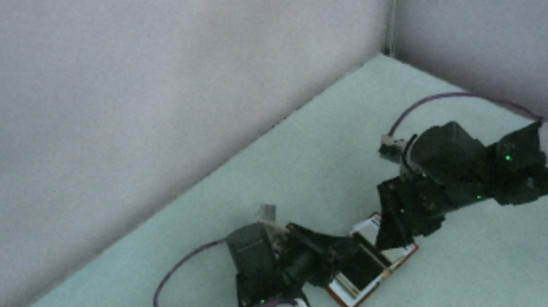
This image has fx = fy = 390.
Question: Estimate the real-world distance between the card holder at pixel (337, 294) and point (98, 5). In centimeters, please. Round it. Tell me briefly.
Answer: That's roughly 54 cm.

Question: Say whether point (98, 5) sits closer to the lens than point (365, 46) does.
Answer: yes

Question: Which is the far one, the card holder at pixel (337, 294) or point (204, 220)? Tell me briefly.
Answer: Looks like point (204, 220).

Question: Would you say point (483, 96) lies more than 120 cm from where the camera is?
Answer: no

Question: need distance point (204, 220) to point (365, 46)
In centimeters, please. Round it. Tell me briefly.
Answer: 63 cm

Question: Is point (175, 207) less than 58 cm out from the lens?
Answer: no

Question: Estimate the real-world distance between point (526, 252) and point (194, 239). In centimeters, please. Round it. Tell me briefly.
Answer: 59 cm or so.

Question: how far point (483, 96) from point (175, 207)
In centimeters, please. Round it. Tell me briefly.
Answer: Roughly 58 cm in a straight line.

